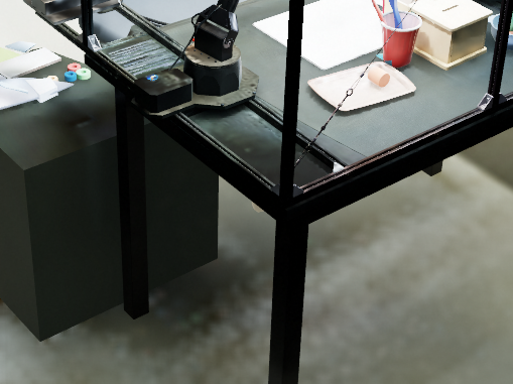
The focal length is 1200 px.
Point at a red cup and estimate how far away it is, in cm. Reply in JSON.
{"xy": [395, 52], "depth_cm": 284.7}
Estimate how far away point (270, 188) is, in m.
2.408
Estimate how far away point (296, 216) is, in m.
2.417
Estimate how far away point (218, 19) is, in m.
2.644
